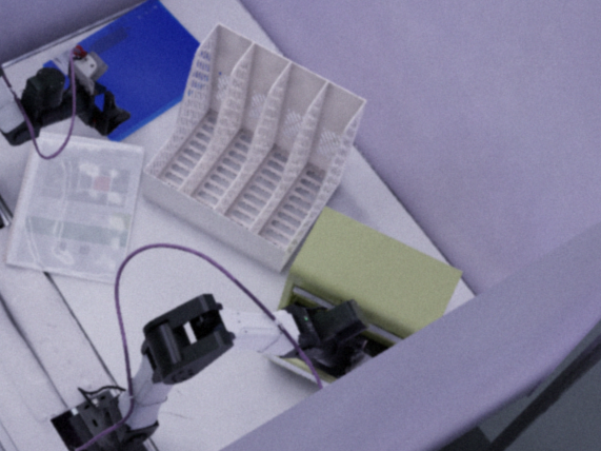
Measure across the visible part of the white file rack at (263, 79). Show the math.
True size ≈ 37.5 cm
Opposite edges: (207, 232), (296, 63)
Size in pixels = √((296 - 207)² + (232 - 63)²) = 191 px
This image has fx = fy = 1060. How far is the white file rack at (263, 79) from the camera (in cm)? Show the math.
Distance from the camera = focal length · true size / size in pixels = 1060 · 37.5 / 191 = 208.1 cm
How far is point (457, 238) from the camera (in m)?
2.107
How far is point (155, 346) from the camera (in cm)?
161.0
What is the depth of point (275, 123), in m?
2.159
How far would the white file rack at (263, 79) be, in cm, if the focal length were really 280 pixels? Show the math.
Distance from the camera = focal length · true size / size in pixels = 280 · 37.5 / 191 = 55.0 cm
